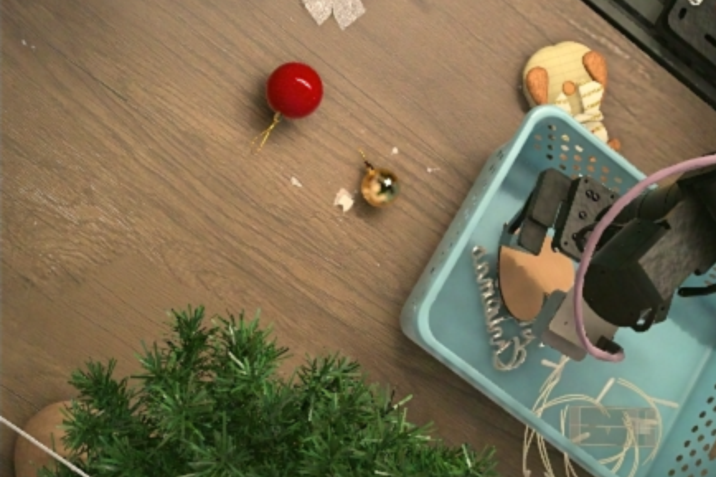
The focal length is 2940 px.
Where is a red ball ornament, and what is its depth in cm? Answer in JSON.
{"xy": [289, 94], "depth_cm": 222.3}
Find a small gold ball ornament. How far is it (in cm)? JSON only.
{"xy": [381, 185], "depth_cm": 227.0}
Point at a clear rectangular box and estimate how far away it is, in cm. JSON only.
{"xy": [622, 428], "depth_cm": 237.0}
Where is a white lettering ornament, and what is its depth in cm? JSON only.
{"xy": [520, 347], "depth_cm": 234.4}
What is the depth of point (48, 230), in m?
2.17
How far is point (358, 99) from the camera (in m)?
2.29
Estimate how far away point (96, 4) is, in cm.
219.5
